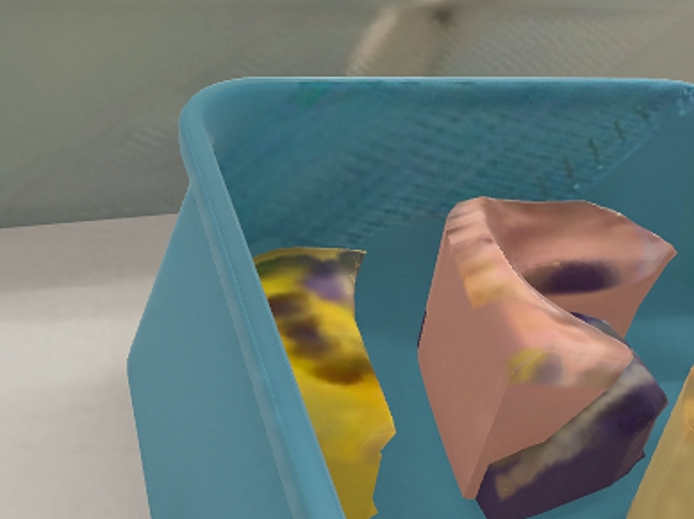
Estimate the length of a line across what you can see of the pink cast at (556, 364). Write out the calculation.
True size: about 4.7 cm
Endpoints: (417, 358), (647, 369)
Apparent size = sqrt((647 - 417)^2 + (369 - 358)^2) = 230 px
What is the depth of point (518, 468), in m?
0.16
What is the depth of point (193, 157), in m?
0.15
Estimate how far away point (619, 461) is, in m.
0.17
